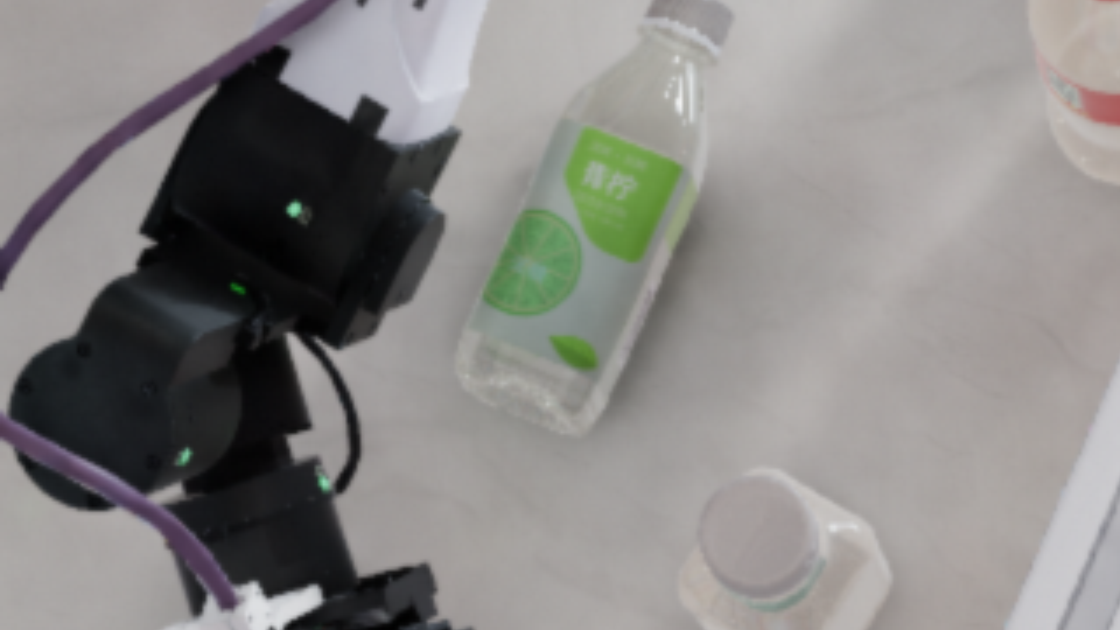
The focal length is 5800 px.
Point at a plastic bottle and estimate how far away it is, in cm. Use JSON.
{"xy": [579, 309], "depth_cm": 207.6}
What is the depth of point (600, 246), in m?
2.081
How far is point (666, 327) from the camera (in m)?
2.130
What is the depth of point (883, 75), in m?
2.147
